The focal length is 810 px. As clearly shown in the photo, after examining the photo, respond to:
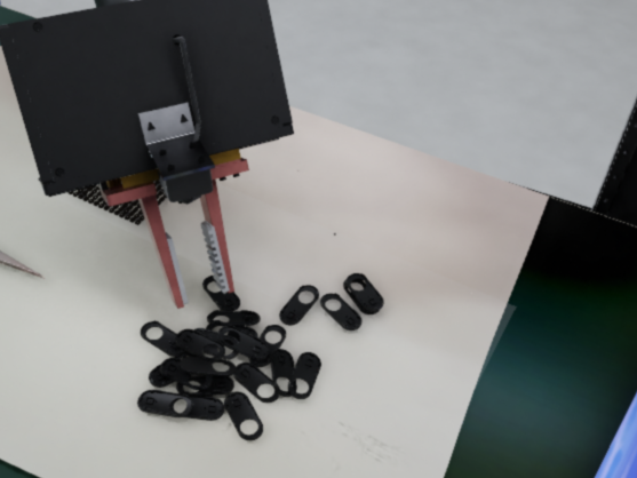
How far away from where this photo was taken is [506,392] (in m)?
0.47

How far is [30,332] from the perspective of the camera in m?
0.49

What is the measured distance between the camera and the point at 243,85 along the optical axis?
1.458 ft

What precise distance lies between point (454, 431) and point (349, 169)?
0.23 m

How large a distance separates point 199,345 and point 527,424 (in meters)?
0.20

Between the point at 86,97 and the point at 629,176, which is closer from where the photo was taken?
the point at 86,97

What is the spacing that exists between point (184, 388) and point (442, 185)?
0.25 meters

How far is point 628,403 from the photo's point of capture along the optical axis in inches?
18.57

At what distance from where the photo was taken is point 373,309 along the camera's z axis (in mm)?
502

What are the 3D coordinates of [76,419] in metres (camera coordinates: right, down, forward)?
(-0.134, 0.100, 0.449)

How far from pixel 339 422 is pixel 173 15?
0.784 ft

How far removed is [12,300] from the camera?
504 mm

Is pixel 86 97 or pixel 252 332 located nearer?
pixel 86 97

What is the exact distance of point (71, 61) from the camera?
411 millimetres

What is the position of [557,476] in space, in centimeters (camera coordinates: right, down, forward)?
(12.9, 12.8, 43.7)

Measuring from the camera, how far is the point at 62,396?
45.8 centimetres

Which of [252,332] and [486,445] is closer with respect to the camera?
[486,445]

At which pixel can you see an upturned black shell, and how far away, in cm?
(198, 366), 46.6 cm
